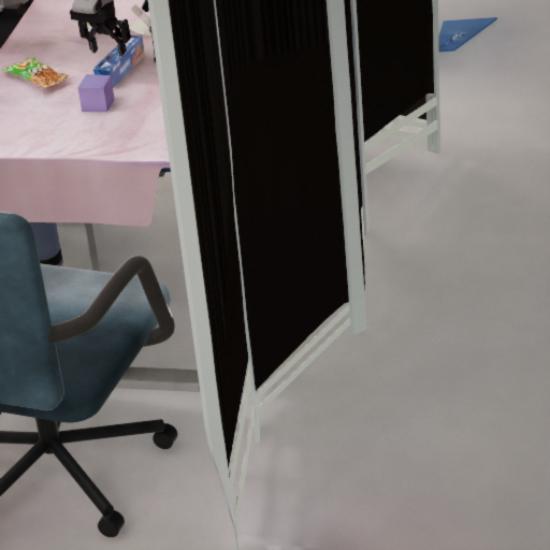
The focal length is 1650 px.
Where along the depth axis is the folding screen near (247, 244), counting from the camera?
=> 4.0 m
From the camera, how far is the office chair near (98, 336)?
=> 3.9 m
If I'm looking through this camera, how far away is the spot at (232, 16)?
=> 3.7 m
I'd like to know which is nearer the camera: the spot at (170, 44) or the spot at (221, 444).
=> The spot at (170, 44)
Tell me the distance between the camera and the purple cube near (97, 97).
=> 4.2 m
